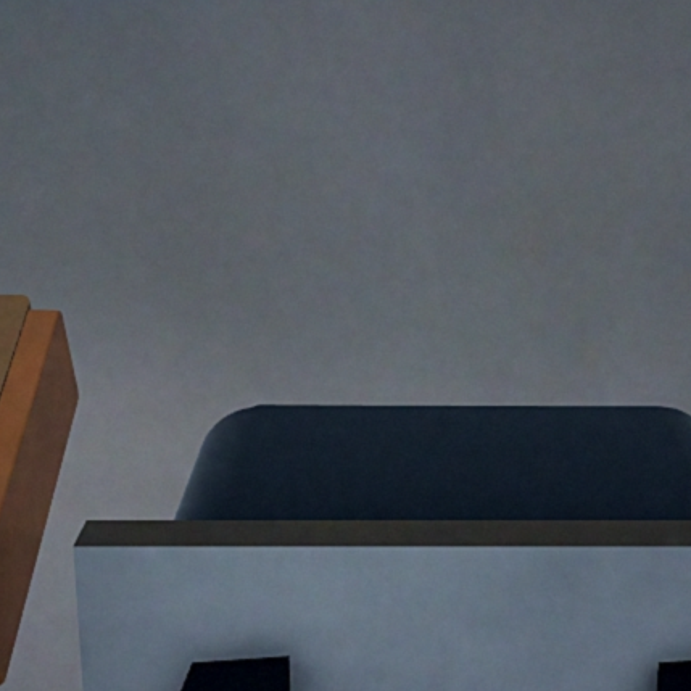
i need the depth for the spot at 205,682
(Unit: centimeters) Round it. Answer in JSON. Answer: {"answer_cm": 5}
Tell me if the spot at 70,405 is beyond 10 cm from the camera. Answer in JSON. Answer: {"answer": true}
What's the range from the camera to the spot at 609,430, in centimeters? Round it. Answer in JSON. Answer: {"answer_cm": 6}
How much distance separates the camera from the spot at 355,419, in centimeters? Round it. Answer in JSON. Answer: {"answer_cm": 6}
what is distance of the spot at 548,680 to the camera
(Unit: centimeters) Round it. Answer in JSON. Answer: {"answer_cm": 5}
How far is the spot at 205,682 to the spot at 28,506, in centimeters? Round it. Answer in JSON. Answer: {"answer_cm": 8}
